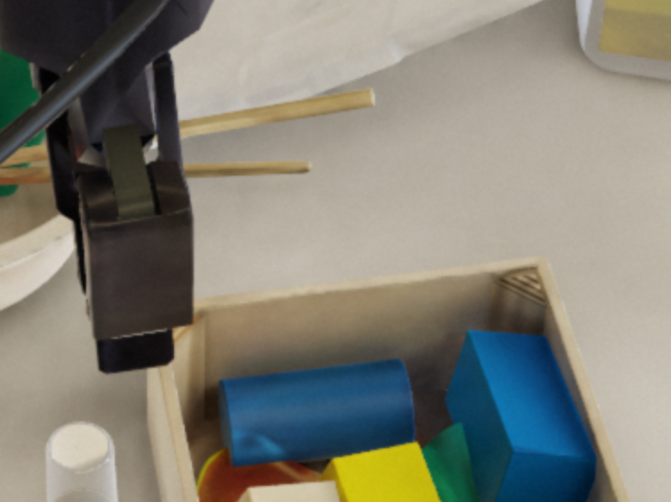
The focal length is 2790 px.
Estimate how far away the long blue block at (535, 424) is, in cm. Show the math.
Actual size ≈ 3.6 cm
Edges: (468, 448), (577, 410)
Size in the image = √((577 − 468)² + (448 − 410)²) = 115 px
Depth = focal length × actual size ÷ size in the image = 2790 × 3.6 ÷ 115 = 87.3 cm
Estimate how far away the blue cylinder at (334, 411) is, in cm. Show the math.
Actual size ≈ 6.1 cm
Edges: (220, 425), (412, 402)
Size in the image = √((412 − 220)² + (425 − 402)²) = 193 px
Depth = focal length × actual size ÷ size in the image = 2790 × 6.1 ÷ 193 = 88.2 cm
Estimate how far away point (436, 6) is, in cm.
91.5
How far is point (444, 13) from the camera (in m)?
0.911
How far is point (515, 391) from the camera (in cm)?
85.7
